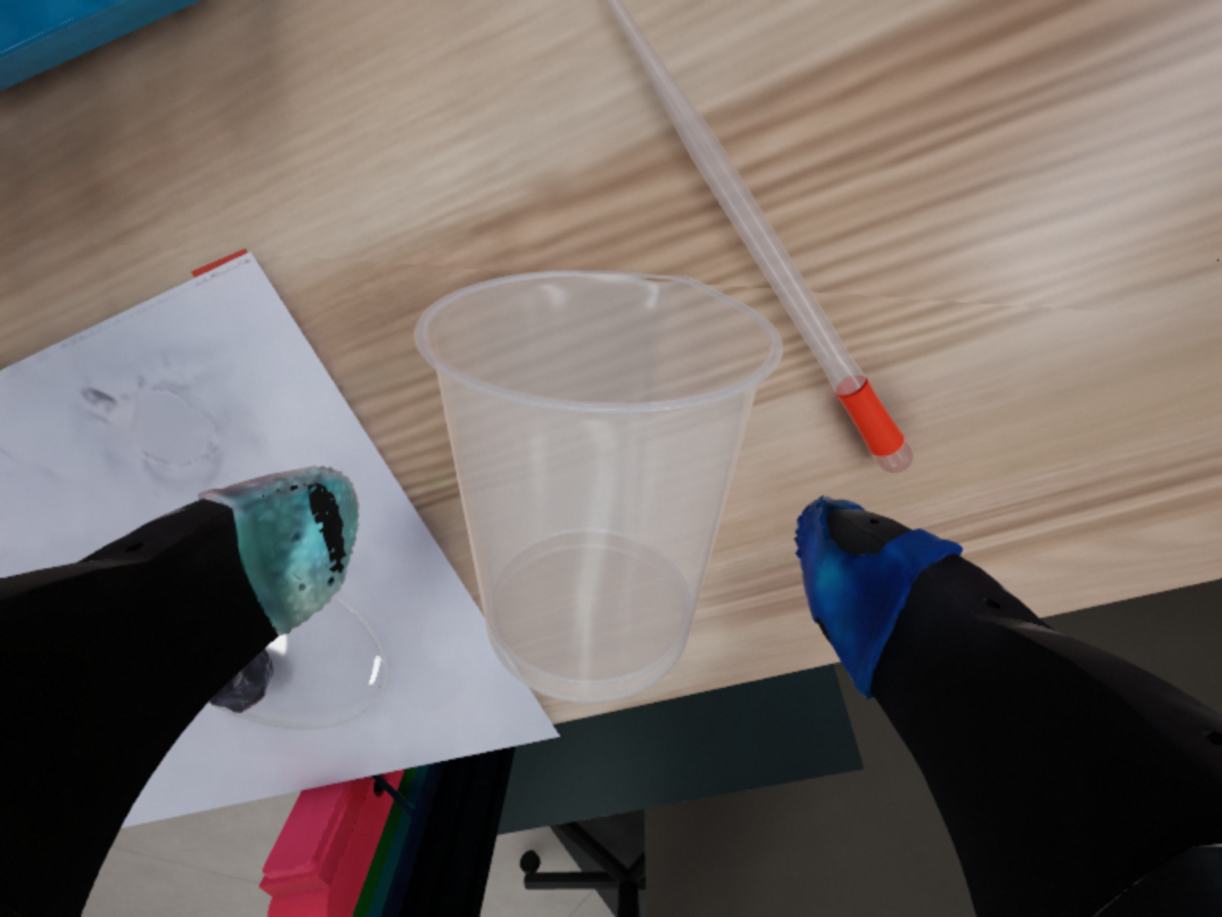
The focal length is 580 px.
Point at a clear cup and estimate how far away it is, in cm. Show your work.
Position in the image: (626, 387)
Endpoints: (580, 270), (677, 660)
Apparent size = √((677 - 580)² + (660 - 270)²) = 402 px
Actual size ≈ 10.8 cm
Depth = focal length × actual size / apparent size = 580 × 10.8 / 402 = 15.6 cm
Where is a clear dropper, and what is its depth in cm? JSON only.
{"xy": [715, 161], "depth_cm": 13.7}
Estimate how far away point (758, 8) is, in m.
0.13
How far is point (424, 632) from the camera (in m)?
0.23
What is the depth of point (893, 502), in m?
0.19
